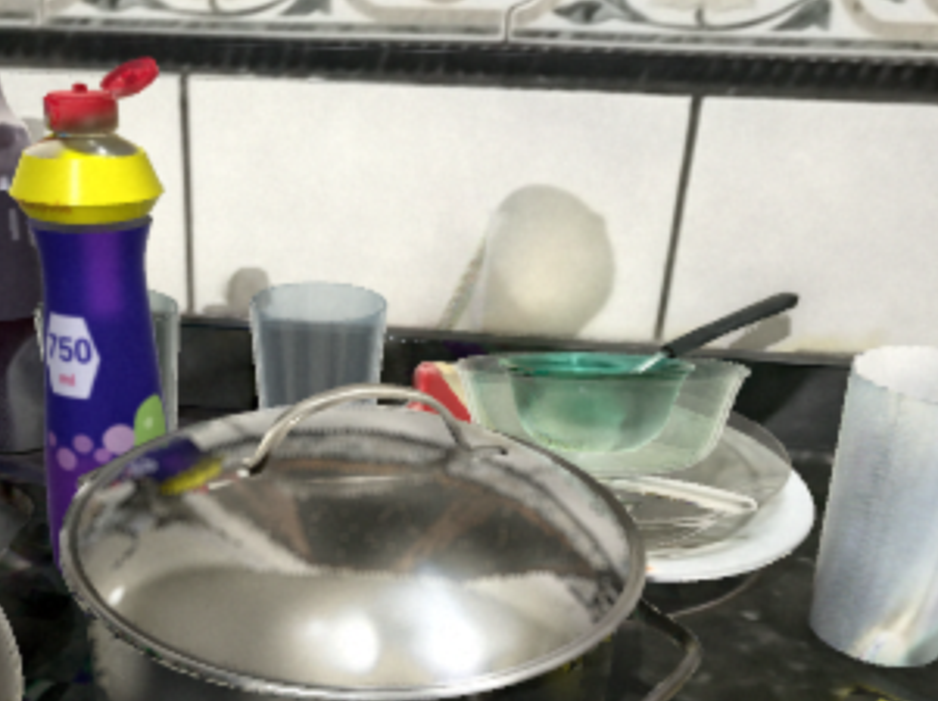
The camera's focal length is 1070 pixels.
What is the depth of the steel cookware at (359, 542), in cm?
42.0
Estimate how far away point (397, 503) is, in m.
0.389
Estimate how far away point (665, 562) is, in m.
0.559
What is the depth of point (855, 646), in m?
0.554
